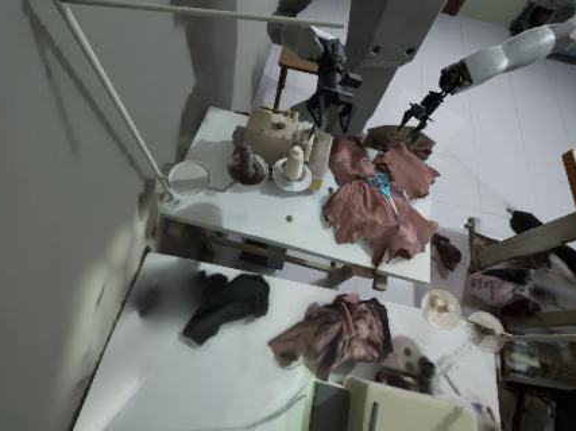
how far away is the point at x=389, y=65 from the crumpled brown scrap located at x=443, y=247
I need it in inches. ~49.0 inches
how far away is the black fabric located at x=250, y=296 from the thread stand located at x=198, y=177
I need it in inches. ~15.2 inches
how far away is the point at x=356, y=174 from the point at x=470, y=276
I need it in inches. ~49.1 inches
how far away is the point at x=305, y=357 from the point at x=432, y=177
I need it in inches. ~32.1 inches
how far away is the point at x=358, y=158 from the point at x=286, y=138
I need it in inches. ~14.2 inches
